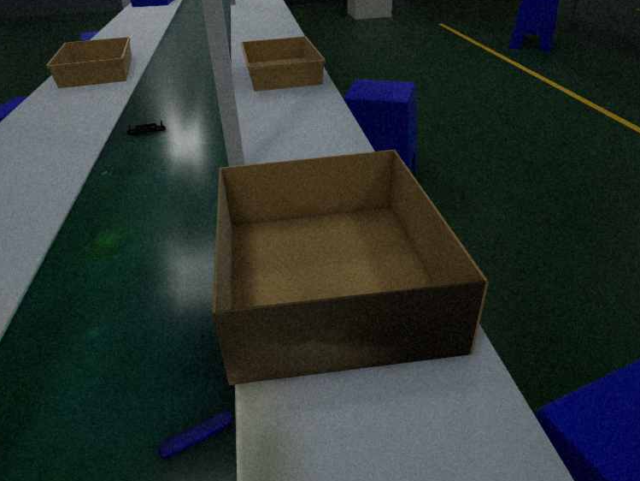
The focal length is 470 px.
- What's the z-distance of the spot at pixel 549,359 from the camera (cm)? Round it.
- Looking through the camera, the spot at pixel 549,359 is about 136 cm away.
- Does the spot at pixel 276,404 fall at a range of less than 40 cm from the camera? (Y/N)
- N.
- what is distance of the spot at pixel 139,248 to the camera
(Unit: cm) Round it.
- The spot at pixel 139,248 lies at roughly 73 cm from the camera.
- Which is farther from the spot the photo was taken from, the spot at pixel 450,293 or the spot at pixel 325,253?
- Of the two, the spot at pixel 450,293 and the spot at pixel 325,253, the farther is the spot at pixel 325,253.
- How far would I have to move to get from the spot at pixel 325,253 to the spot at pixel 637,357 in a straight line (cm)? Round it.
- The 3D distance between the spot at pixel 325,253 and the spot at pixel 637,357 comes to 117 cm.
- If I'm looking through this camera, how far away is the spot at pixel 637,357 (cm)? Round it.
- The camera's distance to the spot at pixel 637,357 comes out to 135 cm.
